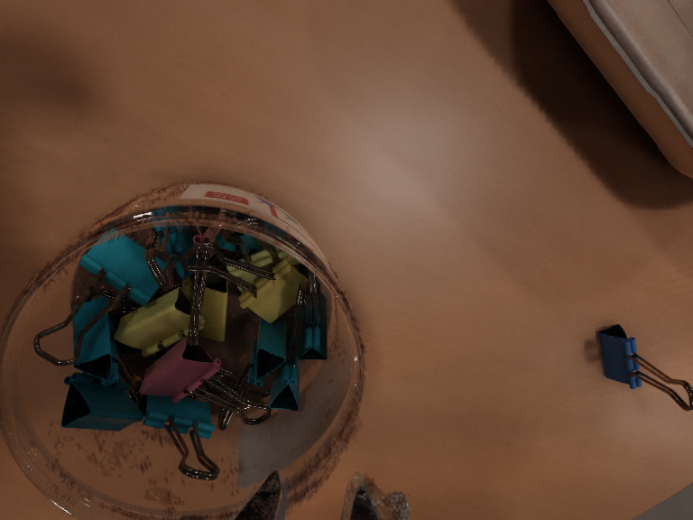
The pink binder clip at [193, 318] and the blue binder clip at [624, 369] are 19.6 cm apart.
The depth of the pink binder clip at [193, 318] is 16.7 cm.
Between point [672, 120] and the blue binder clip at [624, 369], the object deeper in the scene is the blue binder clip at [624, 369].
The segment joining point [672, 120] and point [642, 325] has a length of 12.0 cm.
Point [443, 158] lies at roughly 20.6 cm from the camera.
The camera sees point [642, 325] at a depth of 24.7 cm.
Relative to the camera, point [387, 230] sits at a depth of 20.9 cm.
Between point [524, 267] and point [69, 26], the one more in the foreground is point [69, 26].
